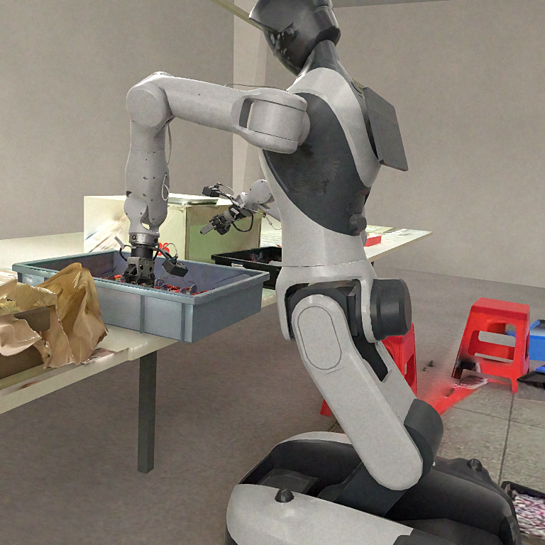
Input: Distance of the spot at column 237, row 236 from the lens?
A. 426 cm
B. 249 cm
Output: B
Input: Given the paper lined box at column 40, row 339 and the white tray at column 181, row 198, return the one closer to the camera.
A. the white tray
B. the paper lined box
Output: B
Input: Tell me which of the spot at column 344, row 473 and the spot at column 69, row 311 sits nearer to the lens.
A. the spot at column 69, row 311
B. the spot at column 344, row 473
Output: A
Input: Looking at this photo, what's the depth of the spot at column 84, row 254?
A. 253 cm
B. 173 cm
Output: B
